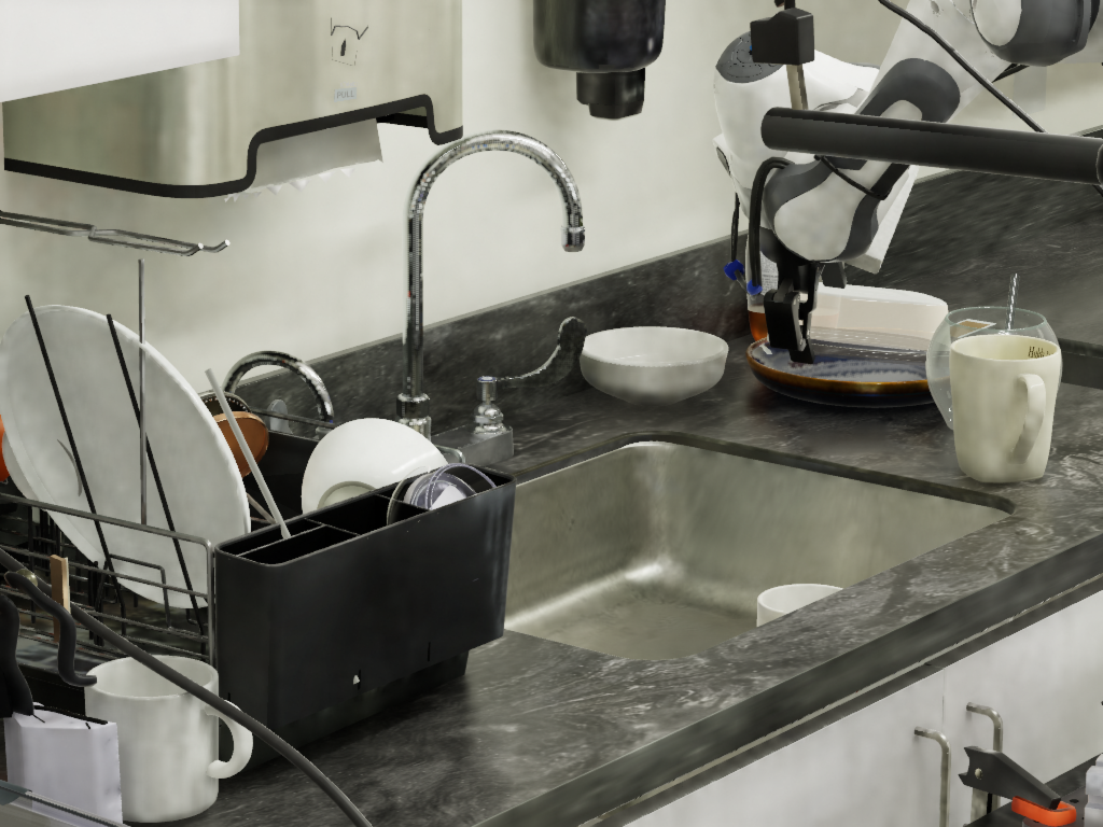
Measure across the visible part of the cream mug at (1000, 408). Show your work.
Actual size ≈ 8.6 cm
Edges: (952, 408), (1054, 408)
Size in pixels = 1054 − 952 = 102 px
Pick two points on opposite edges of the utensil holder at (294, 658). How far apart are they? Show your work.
Actual size ≈ 12.6 cm
Edges: (338, 502), (398, 678)
Size in pixels = √((398 − 338)² + (678 − 502)²) = 186 px
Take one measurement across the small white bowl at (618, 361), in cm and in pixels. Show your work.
Actual size ≈ 13.0 cm
Edges: (580, 366), (724, 366)
Size in pixels = 724 − 580 = 144 px
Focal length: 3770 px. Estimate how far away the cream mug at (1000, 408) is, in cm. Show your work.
Depth = focal length × actual size / size in pixels = 3770 × 8.6 / 102 = 317.9 cm
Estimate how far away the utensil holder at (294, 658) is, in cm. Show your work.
Depth = focal length × actual size / size in pixels = 3770 × 12.6 / 186 = 255.4 cm
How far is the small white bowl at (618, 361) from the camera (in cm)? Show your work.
Depth = focal length × actual size / size in pixels = 3770 × 13.0 / 144 = 340.3 cm
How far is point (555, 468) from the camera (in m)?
3.247
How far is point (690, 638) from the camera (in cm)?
324.2
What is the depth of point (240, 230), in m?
3.064
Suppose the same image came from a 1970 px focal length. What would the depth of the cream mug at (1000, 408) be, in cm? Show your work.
Depth = focal length × actual size / size in pixels = 1970 × 8.6 / 102 = 166.1 cm
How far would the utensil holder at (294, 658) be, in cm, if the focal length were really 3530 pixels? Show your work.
Depth = focal length × actual size / size in pixels = 3530 × 12.6 / 186 = 239.1 cm
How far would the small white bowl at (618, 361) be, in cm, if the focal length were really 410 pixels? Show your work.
Depth = focal length × actual size / size in pixels = 410 × 13.0 / 144 = 37.0 cm
